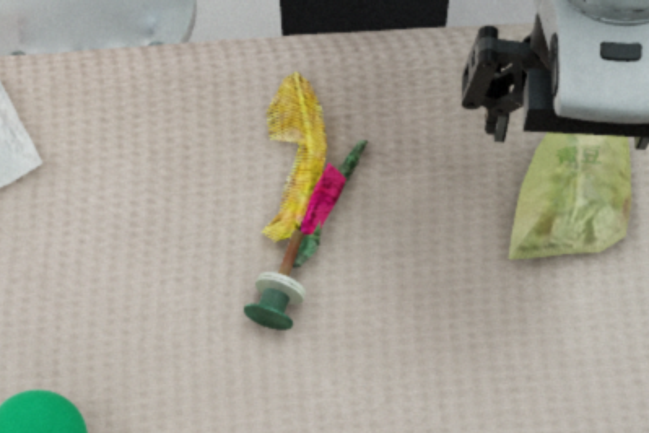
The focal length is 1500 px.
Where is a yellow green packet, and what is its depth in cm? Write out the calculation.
Position in the image: (592, 189)
Edges: (519, 194), (630, 200)
Size in pixels = √((630 - 519)² + (200 - 194)²) = 111 px
True size ≈ 7.6 cm
Distance from the camera = focal length · true size / size in pixels = 1500 · 7.6 / 111 = 102.7 cm
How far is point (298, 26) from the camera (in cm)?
128.1
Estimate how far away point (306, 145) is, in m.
1.060
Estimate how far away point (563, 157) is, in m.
1.029
